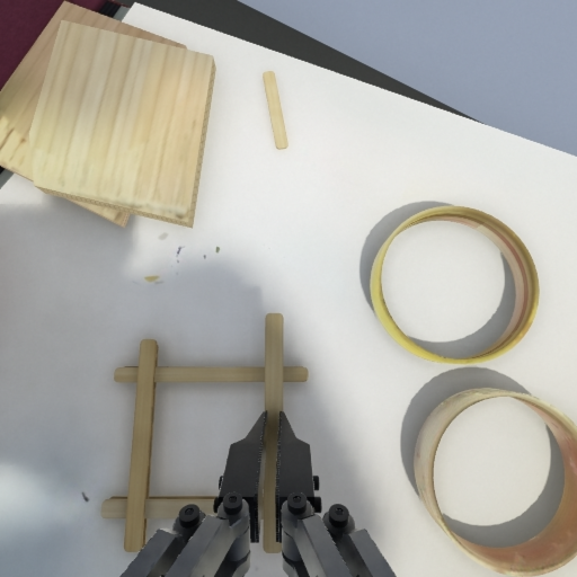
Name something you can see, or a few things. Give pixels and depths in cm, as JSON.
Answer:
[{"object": "beige tape roll", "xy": [559, 544], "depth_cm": 19.1}, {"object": "wooden panel", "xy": [109, 107], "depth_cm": 23.1}, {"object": "yellow tape roll", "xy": [469, 218], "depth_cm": 22.7}, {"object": "tan popsicle stick", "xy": [138, 525], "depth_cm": 19.5}]

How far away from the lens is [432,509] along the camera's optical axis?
0.19 m

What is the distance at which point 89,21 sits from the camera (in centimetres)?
25.6

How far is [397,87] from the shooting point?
3.439ft

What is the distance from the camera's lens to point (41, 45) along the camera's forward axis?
25.2cm

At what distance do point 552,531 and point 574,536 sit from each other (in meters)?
0.01

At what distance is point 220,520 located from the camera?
103 millimetres

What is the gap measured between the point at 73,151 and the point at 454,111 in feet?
3.60

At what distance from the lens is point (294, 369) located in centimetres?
21.3

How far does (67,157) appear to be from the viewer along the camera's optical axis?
0.23 metres

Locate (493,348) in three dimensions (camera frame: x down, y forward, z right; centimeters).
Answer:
(3.6, 21.5, 12.2)

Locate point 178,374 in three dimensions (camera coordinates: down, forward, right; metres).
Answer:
(0.051, 0.212, -0.065)

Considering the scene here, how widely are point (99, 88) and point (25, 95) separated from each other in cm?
5.8

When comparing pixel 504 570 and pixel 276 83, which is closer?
pixel 504 570

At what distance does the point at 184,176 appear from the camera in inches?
8.77

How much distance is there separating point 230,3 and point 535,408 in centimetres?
132.7

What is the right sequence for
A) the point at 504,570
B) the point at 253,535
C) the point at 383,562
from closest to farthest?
the point at 383,562 → the point at 253,535 → the point at 504,570

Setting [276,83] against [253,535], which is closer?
[253,535]
